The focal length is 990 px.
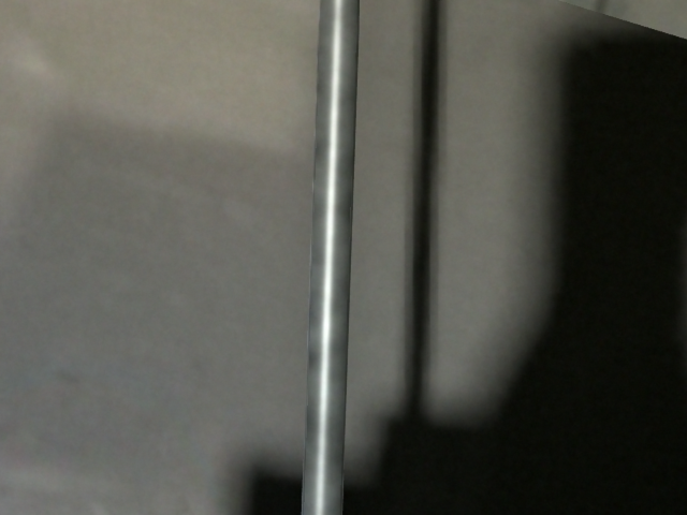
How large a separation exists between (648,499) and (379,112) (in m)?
0.07

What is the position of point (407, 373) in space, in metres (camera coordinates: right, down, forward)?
(0.010, 0.019, 0.162)

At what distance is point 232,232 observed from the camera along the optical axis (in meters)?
0.17

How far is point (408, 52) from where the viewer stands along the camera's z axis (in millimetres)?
160

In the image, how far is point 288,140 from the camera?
0.537 ft

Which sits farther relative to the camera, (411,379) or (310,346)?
(411,379)

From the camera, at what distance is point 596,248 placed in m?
0.16

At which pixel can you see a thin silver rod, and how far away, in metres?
[336, 15], 0.098 metres

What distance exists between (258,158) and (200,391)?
41 millimetres

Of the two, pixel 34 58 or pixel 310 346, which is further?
pixel 34 58

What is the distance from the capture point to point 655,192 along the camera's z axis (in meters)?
0.15

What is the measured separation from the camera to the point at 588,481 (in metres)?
0.16

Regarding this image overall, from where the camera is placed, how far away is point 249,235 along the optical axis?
16.6 cm

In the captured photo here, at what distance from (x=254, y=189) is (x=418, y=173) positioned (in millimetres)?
27

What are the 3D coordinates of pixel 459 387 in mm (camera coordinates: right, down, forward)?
(19, 21, 161)

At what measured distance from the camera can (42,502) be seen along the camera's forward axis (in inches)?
6.88

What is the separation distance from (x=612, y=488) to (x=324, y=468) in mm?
73

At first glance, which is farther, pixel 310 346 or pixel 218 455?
pixel 218 455
